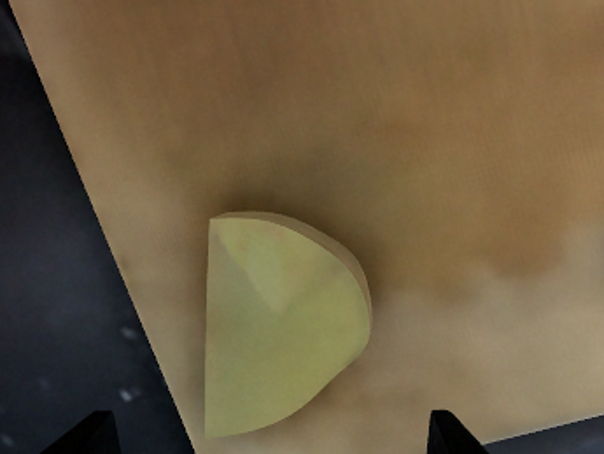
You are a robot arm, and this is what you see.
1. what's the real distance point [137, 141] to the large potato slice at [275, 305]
About 1.8 inches.
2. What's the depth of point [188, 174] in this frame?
About 5.9 inches.
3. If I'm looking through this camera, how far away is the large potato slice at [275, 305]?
About 6.0 inches.
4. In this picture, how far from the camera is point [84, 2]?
About 5.5 inches.
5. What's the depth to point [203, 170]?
About 5.9 inches.
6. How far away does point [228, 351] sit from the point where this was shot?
About 6.1 inches.
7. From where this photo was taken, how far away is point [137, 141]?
About 5.8 inches.
